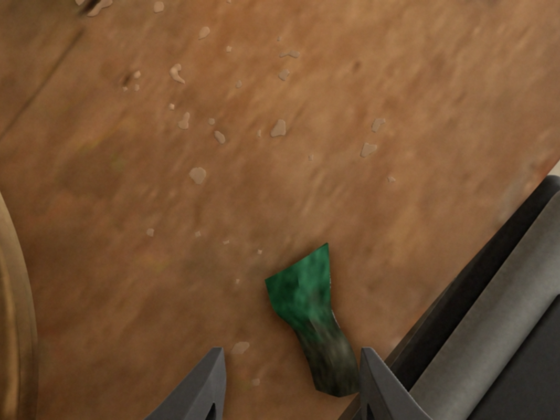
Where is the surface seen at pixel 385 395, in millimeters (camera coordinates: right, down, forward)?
(24, 41, 90)

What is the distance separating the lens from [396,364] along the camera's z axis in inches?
20.91

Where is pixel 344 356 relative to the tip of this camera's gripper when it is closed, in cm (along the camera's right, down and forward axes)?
(1.6, 0.0, 0.3)

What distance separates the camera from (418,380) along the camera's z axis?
0.469 meters

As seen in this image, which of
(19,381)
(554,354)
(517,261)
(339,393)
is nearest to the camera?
(19,381)

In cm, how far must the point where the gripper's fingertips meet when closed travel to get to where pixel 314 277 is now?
2.6

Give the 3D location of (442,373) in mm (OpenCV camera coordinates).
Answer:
(177, 178, 436)

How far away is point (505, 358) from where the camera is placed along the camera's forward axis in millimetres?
408

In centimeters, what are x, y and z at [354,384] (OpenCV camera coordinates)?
(2.3, 5.3, 12.5)

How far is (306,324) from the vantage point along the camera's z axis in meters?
0.126

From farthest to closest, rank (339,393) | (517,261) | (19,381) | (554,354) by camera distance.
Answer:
(517,261), (554,354), (339,393), (19,381)

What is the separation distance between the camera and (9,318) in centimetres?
9.8

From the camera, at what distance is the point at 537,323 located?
40.5cm

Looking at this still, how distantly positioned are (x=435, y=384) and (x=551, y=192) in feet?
0.908

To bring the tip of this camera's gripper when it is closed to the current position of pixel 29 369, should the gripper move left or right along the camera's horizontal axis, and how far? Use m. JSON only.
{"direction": "left", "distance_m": 0.063}

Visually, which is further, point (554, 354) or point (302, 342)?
point (554, 354)

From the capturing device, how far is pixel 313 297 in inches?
5.02

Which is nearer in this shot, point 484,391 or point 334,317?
point 334,317

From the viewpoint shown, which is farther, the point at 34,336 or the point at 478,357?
the point at 478,357

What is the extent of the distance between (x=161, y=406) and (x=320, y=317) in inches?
2.17

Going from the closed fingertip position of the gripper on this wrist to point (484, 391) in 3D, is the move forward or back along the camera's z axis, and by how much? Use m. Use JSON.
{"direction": "forward", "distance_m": 0.286}

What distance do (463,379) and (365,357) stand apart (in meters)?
0.377

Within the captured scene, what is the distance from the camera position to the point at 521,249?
1.468 ft

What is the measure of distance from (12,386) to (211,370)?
4.4 centimetres

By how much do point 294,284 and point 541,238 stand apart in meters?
0.418

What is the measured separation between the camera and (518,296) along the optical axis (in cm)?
41.8

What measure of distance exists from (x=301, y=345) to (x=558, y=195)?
0.455m
